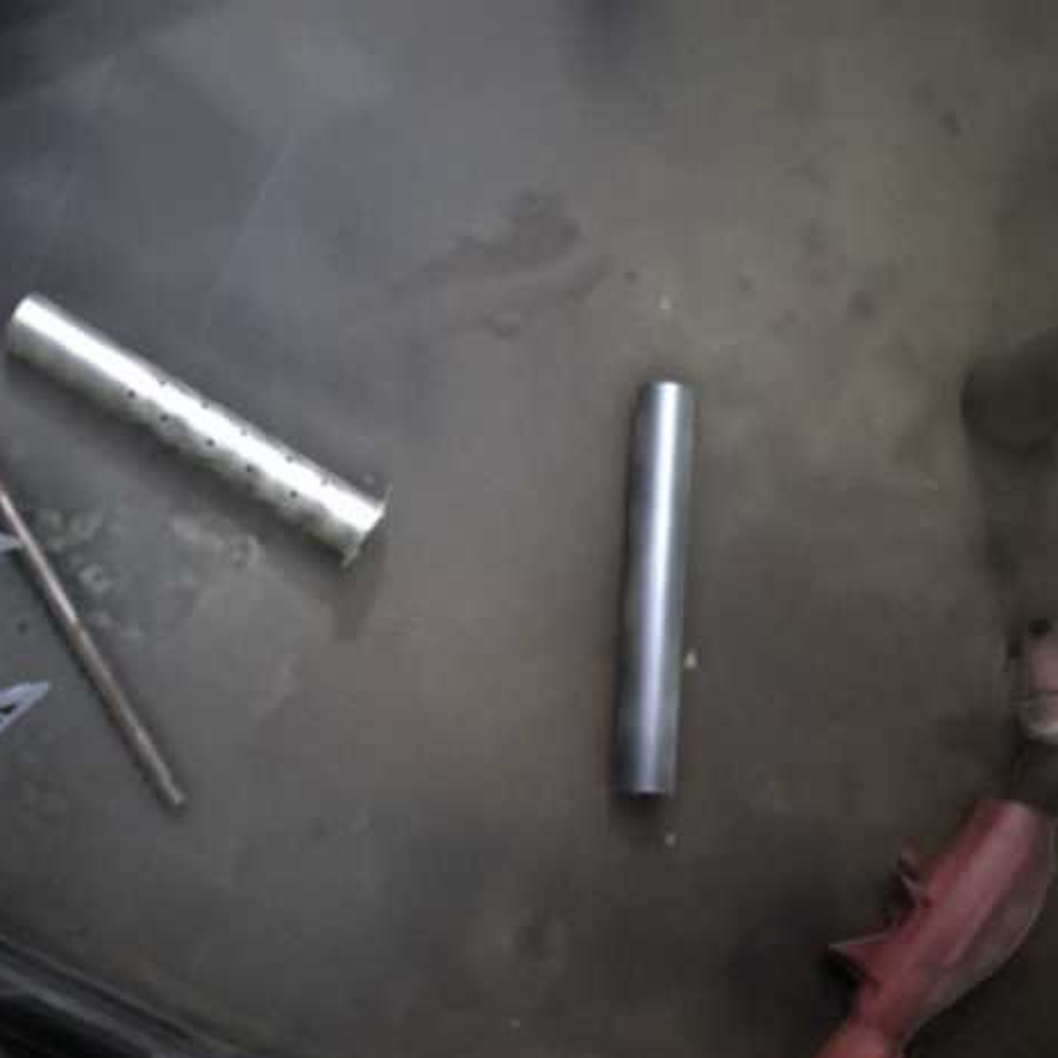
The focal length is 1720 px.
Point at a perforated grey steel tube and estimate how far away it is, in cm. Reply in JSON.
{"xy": [178, 409], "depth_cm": 62.0}
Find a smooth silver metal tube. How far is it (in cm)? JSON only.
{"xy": [655, 620], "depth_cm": 64.9}
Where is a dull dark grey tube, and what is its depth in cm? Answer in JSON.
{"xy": [1015, 391], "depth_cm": 67.3}
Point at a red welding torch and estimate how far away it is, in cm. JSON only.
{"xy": [938, 945], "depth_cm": 64.5}
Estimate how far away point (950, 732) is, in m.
0.691
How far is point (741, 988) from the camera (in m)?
0.659
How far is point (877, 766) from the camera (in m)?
0.683
